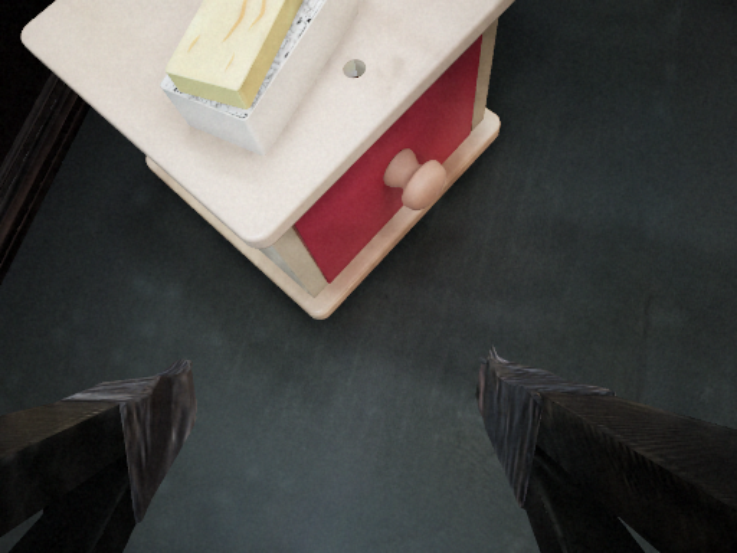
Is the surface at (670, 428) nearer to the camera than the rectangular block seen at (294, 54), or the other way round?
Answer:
surface at (670, 428)
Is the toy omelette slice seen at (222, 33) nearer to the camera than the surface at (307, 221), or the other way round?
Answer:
toy omelette slice seen at (222, 33)
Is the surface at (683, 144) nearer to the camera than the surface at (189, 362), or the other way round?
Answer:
surface at (189, 362)
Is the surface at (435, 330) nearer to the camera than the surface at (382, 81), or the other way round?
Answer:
surface at (382, 81)
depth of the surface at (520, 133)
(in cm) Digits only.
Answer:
30.2
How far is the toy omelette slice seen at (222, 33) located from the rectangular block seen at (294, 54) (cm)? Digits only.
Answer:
2.4
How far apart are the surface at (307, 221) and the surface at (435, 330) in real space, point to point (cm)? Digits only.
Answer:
9.9
